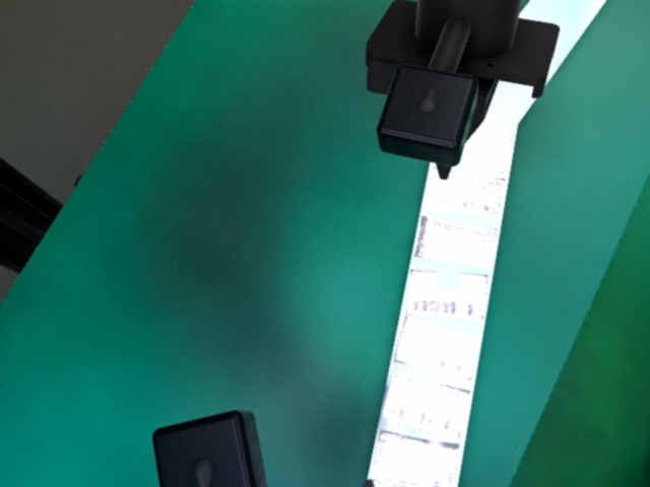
Measured end to end, the white label at 439,241 is approximately 59 mm.
A gripper closing on the white label at 439,241 needs an opening of about 30 mm.
